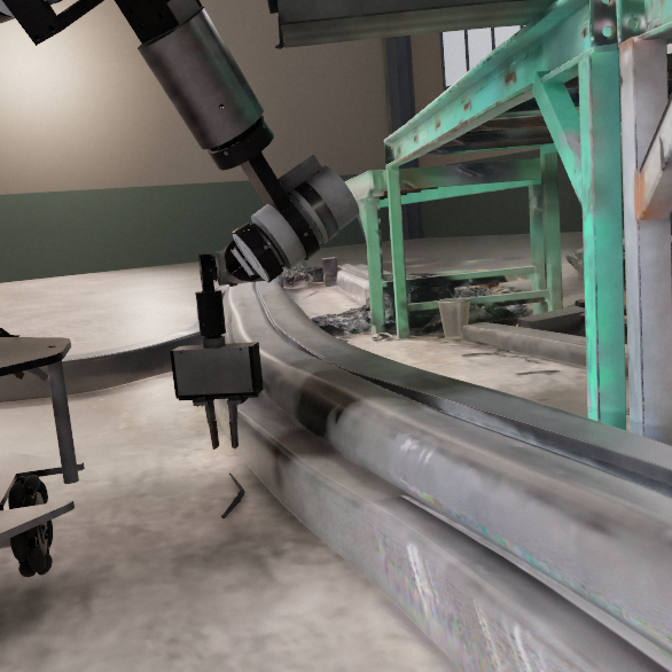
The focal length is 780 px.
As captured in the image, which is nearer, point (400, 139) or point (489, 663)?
point (489, 663)

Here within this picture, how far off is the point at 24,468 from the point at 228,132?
607 mm

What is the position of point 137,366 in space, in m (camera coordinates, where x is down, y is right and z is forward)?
(0.099, -0.644, 2.530)

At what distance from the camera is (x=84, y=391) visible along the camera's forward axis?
2.411 meters

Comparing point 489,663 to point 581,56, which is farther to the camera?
point 581,56

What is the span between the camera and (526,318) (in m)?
2.638

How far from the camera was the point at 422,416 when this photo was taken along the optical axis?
1.062 metres

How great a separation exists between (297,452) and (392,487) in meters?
0.250

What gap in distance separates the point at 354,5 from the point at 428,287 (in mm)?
2011

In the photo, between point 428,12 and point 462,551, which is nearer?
point 462,551

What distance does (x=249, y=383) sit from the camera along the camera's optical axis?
1289 mm

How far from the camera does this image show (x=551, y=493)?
0.751 metres

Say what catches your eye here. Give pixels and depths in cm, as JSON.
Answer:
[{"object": "long grey strip", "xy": [533, 344], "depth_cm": 236.6}, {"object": "plastic cup", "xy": [451, 326], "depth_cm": 279.5}, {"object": "green metal rack", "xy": [532, 79], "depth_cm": 134.6}]

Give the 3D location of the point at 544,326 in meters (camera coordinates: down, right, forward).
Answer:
(-0.031, 0.677, 2.564)

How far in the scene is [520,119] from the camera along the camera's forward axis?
2.107 m

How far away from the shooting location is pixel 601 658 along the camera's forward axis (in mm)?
603

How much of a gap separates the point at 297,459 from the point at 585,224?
0.545 m

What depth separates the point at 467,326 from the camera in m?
2.723
